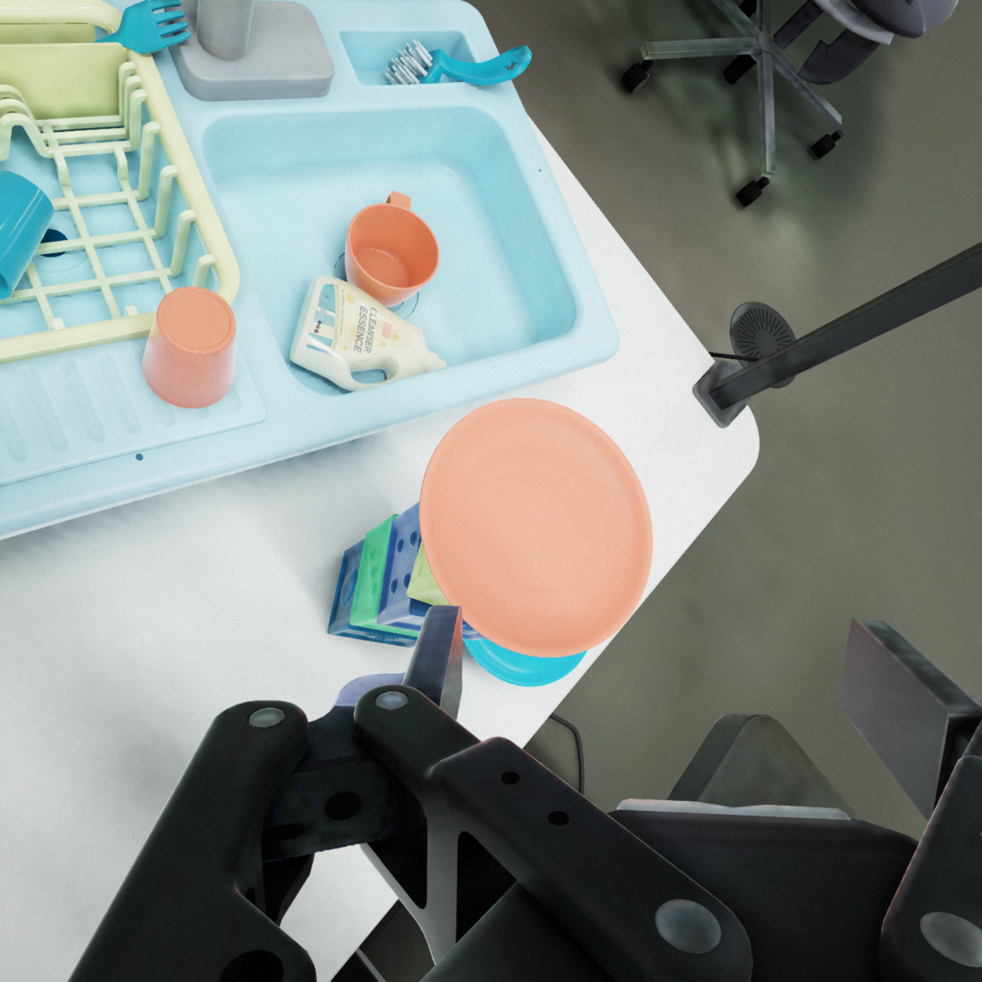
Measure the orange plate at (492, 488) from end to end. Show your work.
Real span ≈ 9.8 cm
Opposite edges: (476, 408), (595, 646)
Apparent span = √((595 − 476)² + (646 − 408)²) = 266 px
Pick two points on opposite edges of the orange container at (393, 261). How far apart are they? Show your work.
Real span ≈ 5.9 cm
Opposite edges: (360, 211), (414, 294)
Apparent span = √((414 − 360)² + (294 − 211)²) = 99 px
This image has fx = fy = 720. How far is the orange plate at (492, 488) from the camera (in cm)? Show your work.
Distance = focal length × real span ÷ apparent span = 720 × 9.8 ÷ 266 = 26.5 cm
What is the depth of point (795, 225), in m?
1.83
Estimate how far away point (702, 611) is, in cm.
140.4
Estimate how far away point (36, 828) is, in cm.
35.8
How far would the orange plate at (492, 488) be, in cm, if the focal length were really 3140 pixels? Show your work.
Distance = focal length × real span ÷ apparent span = 3140 × 9.8 ÷ 266 = 115.7 cm
